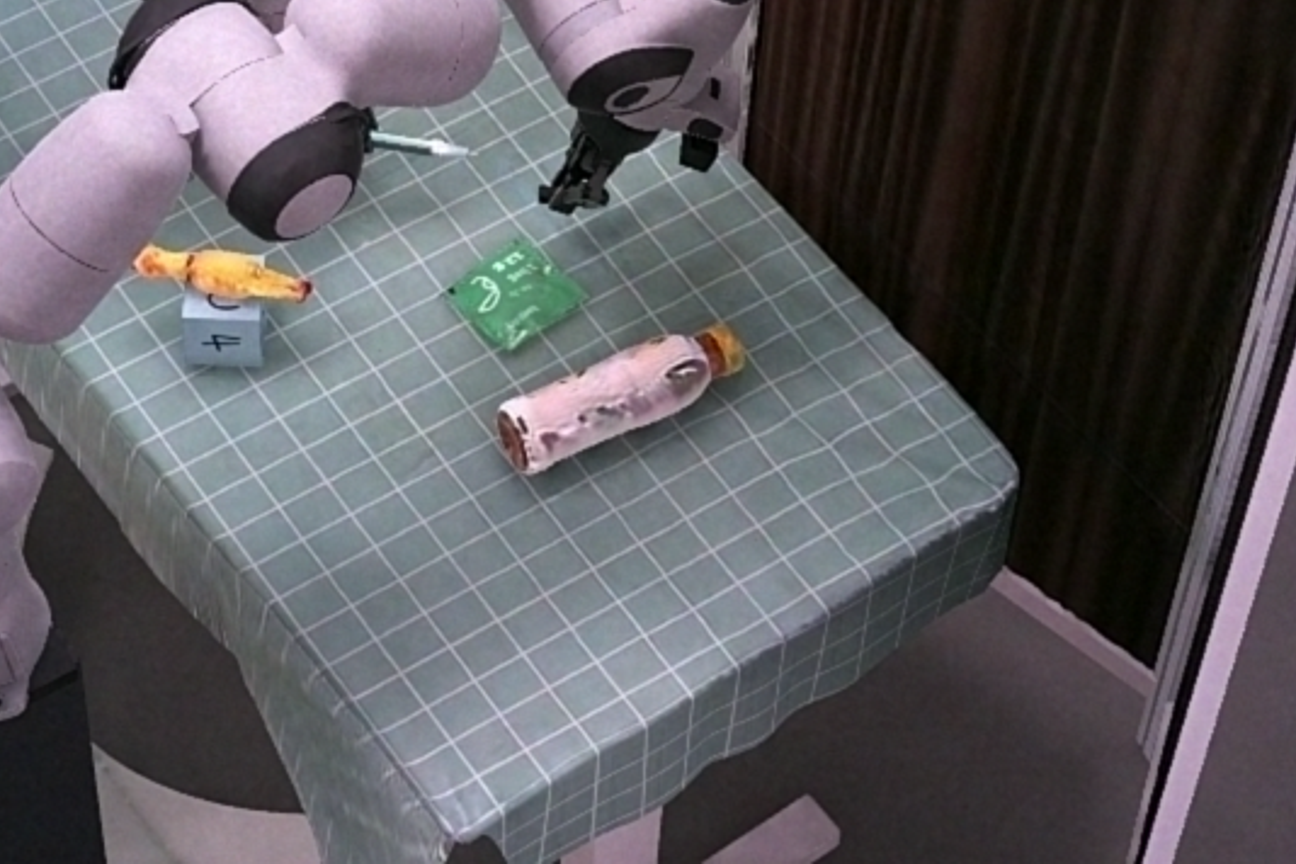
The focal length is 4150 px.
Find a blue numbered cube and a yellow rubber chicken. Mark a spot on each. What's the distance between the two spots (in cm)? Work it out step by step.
Blue numbered cube: at (212, 328), depth ~ 352.4 cm
Yellow rubber chicken: at (222, 277), depth ~ 350.2 cm
Difference in the image plane ~ 4.5 cm
Depth difference = 352.4 - 350.2 = 2.2 cm
Total distance = sqrt(difference in the image plane**2 + depth difference**2) = sqrt(4.5**2 + 2.2**2) = 5.0 cm
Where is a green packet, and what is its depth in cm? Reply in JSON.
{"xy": [540, 297], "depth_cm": 362.3}
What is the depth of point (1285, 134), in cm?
349.9
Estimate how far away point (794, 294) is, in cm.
365.3
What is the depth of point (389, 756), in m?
3.359
